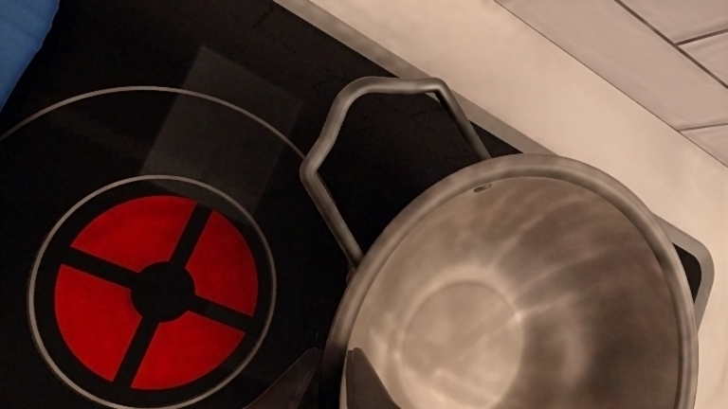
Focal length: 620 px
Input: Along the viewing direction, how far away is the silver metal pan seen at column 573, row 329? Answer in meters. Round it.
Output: 0.17 meters
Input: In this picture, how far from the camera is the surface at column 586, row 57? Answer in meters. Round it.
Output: 0.22 meters
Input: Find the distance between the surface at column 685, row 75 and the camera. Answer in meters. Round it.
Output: 0.21 meters
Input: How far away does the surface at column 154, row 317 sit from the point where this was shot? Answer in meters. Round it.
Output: 0.16 meters
